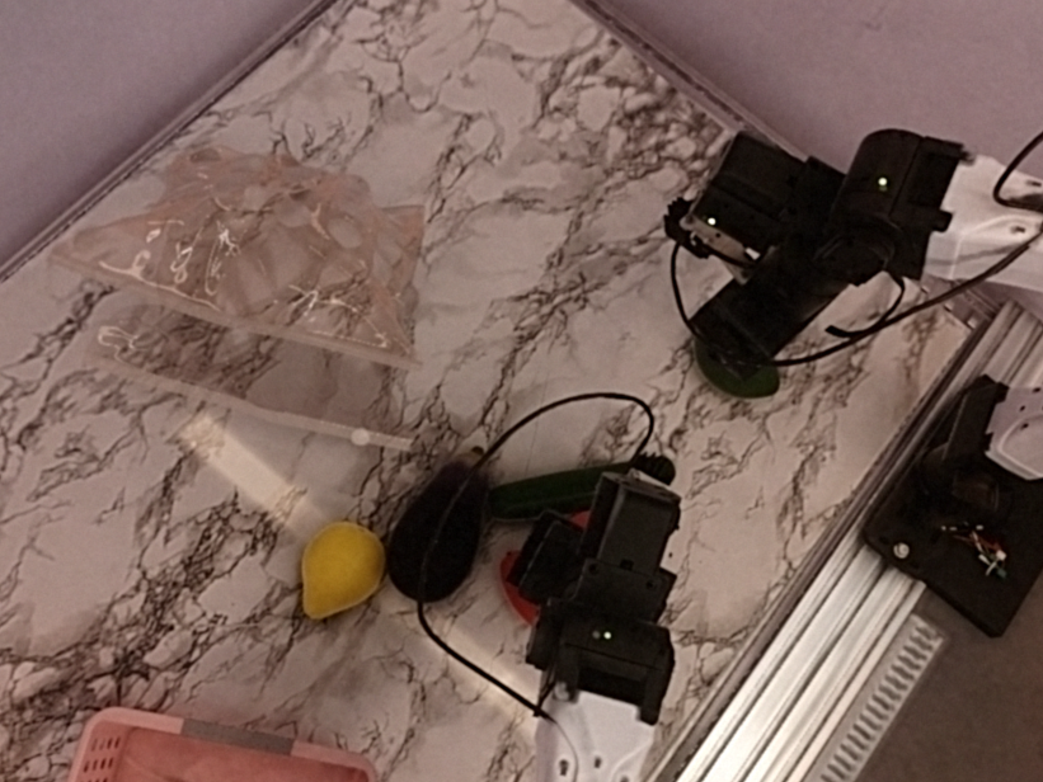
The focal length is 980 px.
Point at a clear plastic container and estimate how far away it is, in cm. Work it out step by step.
Position in the image: (203, 246)
Edges: (80, 233), (402, 320)
Span in the image = sqrt((402 - 80)^2 + (320 - 233)^2) = 334 px
Real span: about 23.2 cm
Depth = focal length * real span / span in the image = 980 * 23.2 / 334 = 68.1 cm
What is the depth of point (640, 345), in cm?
94.0
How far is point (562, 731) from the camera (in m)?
0.538
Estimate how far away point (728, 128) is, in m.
1.035
